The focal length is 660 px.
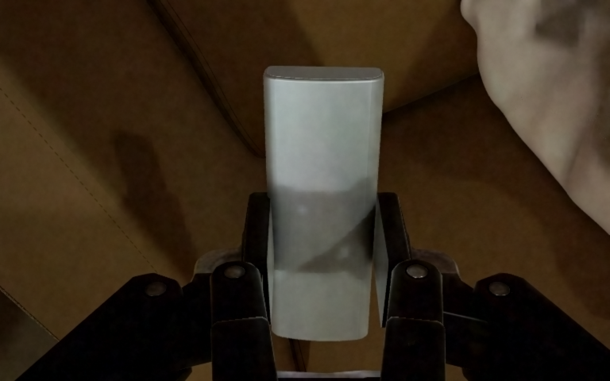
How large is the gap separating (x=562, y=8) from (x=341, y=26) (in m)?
0.179

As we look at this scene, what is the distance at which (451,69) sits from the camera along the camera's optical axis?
0.622 meters

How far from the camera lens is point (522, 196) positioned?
50.0 centimetres

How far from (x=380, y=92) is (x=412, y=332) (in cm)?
6.8

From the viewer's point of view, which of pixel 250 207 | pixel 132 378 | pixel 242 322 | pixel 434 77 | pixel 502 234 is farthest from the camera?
pixel 434 77

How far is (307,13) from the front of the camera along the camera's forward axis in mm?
563

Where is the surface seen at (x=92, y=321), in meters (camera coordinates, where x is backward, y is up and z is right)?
(-0.142, -0.028, -0.046)

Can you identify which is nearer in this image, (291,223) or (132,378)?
(132,378)

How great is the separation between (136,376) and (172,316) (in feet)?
0.068

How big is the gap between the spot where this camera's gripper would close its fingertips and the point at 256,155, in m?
0.507

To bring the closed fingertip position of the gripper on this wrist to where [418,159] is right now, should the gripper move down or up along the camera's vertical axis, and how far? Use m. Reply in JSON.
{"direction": "up", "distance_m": 0.036}

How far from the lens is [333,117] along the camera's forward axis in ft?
0.575

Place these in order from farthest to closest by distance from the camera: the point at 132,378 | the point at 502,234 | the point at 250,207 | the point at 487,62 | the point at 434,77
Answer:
the point at 434,77 → the point at 487,62 → the point at 502,234 → the point at 250,207 → the point at 132,378

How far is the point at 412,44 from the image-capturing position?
589 millimetres

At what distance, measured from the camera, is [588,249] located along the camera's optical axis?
0.456 metres

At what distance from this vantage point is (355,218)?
0.629 feet

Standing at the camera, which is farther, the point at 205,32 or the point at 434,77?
the point at 434,77

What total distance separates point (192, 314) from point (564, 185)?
388 millimetres

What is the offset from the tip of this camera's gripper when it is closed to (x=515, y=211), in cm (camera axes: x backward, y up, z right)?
(-29.2, -0.7, 15.2)

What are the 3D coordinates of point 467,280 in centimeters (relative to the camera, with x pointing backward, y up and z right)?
(-47.9, -6.5, 11.7)

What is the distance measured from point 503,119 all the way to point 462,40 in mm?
85

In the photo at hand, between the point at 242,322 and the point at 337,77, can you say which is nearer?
the point at 242,322

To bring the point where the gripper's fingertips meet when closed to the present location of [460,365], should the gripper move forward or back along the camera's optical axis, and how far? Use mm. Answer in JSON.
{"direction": "back", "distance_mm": 44}

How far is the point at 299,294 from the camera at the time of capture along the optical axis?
206 millimetres

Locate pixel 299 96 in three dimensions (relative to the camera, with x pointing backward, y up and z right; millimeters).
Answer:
(-173, 25, -1)

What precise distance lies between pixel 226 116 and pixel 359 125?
18.97 inches

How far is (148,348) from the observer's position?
15.4cm
